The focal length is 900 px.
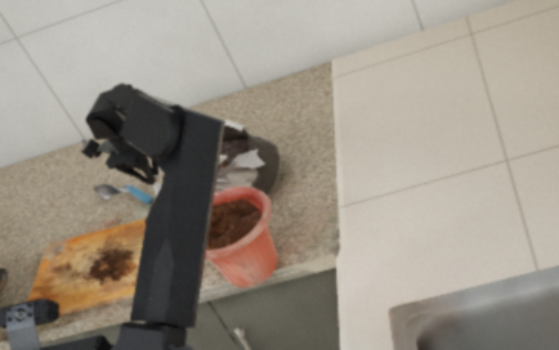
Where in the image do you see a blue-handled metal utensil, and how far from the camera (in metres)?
(103, 191), 2.034 metres

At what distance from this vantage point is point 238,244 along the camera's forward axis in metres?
1.528

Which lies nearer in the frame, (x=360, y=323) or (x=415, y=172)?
(x=360, y=323)

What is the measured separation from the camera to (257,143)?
5.984 ft

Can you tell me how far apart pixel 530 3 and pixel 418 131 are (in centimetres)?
43.2

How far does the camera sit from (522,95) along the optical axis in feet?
5.675

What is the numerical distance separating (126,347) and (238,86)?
0.954 metres

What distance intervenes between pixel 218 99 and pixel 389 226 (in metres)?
0.706

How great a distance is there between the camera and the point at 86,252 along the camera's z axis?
1.885 meters

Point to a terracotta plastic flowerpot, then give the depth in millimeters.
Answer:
(238, 264), 1584 millimeters

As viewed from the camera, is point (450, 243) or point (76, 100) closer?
point (450, 243)

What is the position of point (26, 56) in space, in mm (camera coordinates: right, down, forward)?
(-588, -277, 2100)

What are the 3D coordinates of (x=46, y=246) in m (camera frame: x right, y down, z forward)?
(-0.502, 0.154, 1.958)

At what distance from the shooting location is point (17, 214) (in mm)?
2125

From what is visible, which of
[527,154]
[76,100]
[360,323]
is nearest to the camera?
[360,323]

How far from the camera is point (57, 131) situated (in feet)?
7.349

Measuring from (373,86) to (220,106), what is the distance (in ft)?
1.290

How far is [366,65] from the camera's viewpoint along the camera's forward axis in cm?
201.8

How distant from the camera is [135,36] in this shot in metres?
2.059
